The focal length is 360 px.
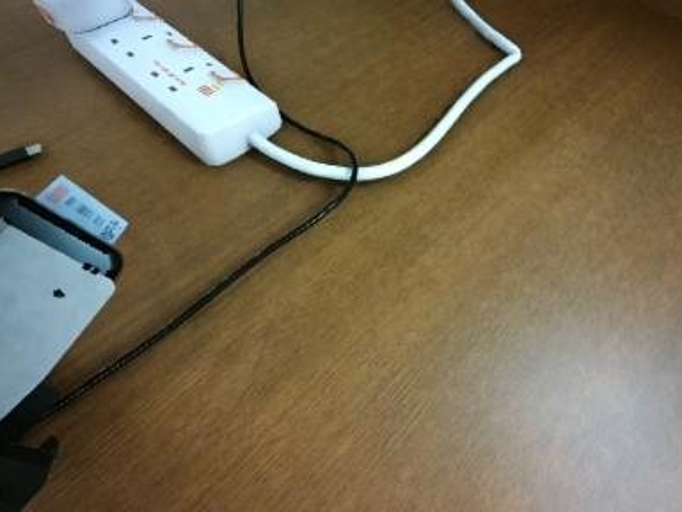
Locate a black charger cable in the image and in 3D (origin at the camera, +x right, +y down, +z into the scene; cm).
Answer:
(219, 288), at (-6.3, 1.7, 19.5)

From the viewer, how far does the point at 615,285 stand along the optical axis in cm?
21.2

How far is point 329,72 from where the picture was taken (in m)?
0.314

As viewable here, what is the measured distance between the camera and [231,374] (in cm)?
19.1

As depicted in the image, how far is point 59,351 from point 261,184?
0.538 ft

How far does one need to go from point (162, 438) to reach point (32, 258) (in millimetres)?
109

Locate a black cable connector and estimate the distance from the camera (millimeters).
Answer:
(15,157), 257 millimeters

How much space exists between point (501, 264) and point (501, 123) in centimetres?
13.2

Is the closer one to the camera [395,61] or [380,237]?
[380,237]

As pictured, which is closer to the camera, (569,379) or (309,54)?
(569,379)

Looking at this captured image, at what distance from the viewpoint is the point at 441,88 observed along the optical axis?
305 millimetres

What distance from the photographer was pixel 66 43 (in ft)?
1.087

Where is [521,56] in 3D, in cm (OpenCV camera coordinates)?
(17.1, -18.9, 32.8)

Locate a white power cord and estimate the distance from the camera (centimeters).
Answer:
[505,47], 32.4 centimeters

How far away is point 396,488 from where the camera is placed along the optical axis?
16.4 cm

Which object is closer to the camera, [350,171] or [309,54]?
[350,171]

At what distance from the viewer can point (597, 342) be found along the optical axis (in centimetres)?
19.5

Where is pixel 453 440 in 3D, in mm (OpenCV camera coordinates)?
(56, 90, 173)

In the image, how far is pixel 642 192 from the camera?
0.812ft

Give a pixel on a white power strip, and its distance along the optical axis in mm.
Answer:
[139,45], 281 mm

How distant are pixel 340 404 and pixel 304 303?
0.059 metres
